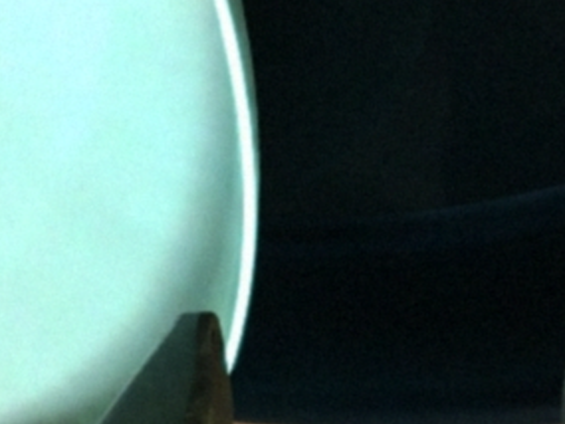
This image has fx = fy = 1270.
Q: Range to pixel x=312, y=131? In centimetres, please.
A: It's 17.0 cm away.
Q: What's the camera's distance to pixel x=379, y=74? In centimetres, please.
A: It's about 15.9 cm away.
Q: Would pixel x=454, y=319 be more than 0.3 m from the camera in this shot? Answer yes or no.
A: No.
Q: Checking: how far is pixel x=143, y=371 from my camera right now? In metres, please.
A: Somewhere near 0.088 m.
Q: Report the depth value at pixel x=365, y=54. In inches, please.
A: I'd say 6.2 in.
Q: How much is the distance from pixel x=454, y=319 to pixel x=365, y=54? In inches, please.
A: Close to 1.4 in.
